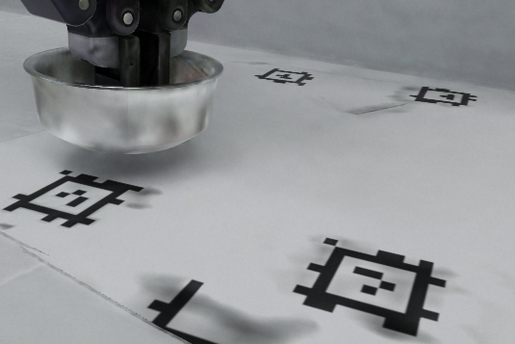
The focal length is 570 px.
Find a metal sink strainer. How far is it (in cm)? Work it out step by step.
Pixel: (71, 96)
Opposite edges: (34, 98), (213, 104)
Span in pixels = √((213 − 34)² + (104 − 98)²) = 179 px
Real span ≈ 6.7 cm
Distance = focal length × real span ÷ span in pixels = 570 × 6.7 ÷ 179 = 21.3 cm
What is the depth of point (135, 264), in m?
0.17
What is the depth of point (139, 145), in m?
0.21
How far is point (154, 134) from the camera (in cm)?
20.7
